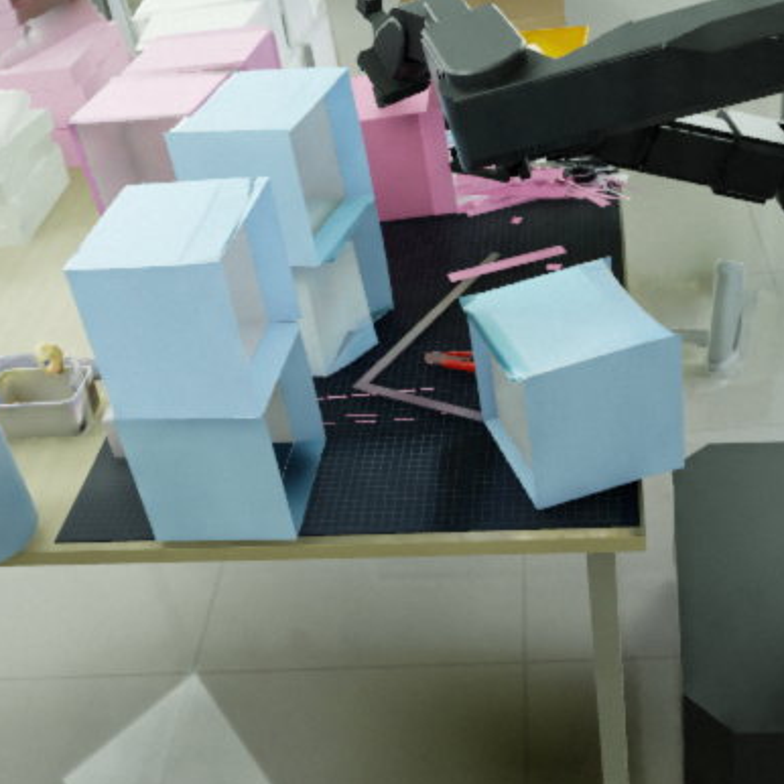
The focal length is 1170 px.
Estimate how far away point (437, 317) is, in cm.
143.2
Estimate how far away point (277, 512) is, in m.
1.136
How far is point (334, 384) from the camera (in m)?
1.357
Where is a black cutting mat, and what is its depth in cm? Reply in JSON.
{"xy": [358, 462], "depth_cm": 123.5}
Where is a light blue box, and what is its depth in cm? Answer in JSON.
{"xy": [608, 390], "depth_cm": 106.0}
